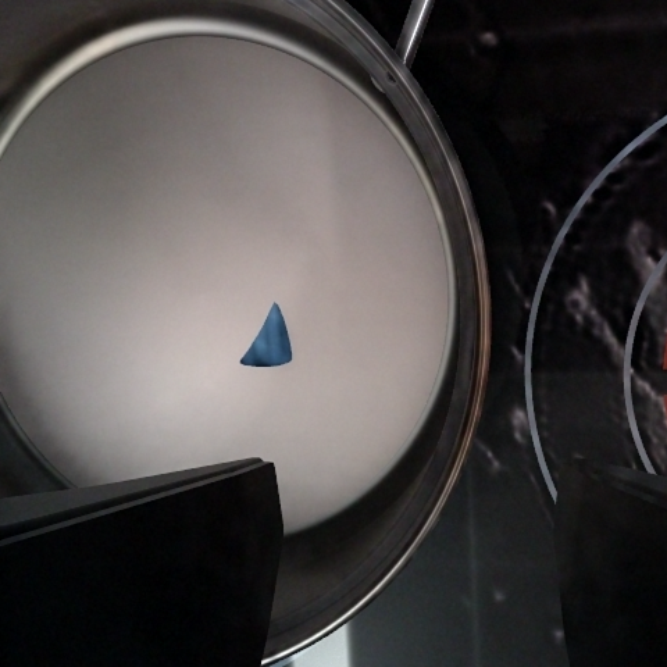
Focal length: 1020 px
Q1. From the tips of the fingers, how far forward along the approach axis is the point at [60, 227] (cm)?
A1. 6.0 cm.

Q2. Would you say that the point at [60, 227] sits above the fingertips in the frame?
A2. Yes.

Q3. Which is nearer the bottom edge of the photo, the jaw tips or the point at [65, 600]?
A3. The point at [65, 600].

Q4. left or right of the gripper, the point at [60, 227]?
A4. Left.

